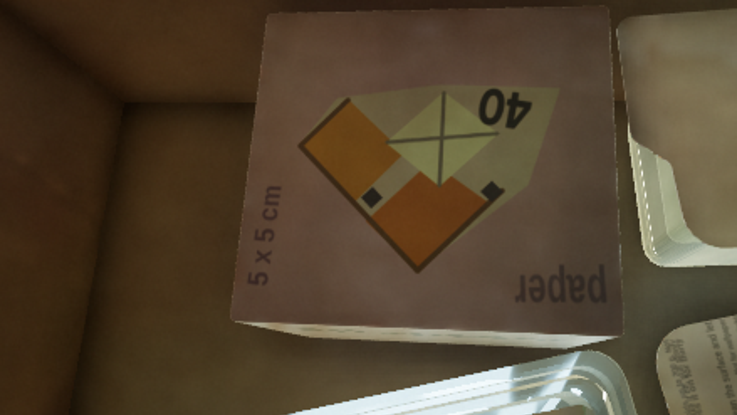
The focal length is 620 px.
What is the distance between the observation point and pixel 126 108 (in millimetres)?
175

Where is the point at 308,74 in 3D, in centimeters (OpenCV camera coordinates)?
(-1.1, -2.3, 10.9)

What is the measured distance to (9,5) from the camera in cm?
13.1

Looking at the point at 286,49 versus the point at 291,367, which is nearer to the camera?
the point at 286,49

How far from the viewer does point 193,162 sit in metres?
0.167

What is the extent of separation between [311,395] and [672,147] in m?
0.096

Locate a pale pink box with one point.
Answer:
[348, 167]

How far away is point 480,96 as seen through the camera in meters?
0.103

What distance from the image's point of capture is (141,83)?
0.163 meters

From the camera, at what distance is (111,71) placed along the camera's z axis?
158 mm

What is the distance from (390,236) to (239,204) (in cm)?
7.4

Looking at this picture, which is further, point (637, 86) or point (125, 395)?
point (125, 395)

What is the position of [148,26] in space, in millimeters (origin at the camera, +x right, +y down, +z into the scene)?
(-48, -40, 135)

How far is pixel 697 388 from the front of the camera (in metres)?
0.115

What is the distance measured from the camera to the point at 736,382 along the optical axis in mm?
115

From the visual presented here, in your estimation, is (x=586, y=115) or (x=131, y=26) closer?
(x=586, y=115)

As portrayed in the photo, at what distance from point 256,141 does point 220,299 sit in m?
0.063

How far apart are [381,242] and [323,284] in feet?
0.038
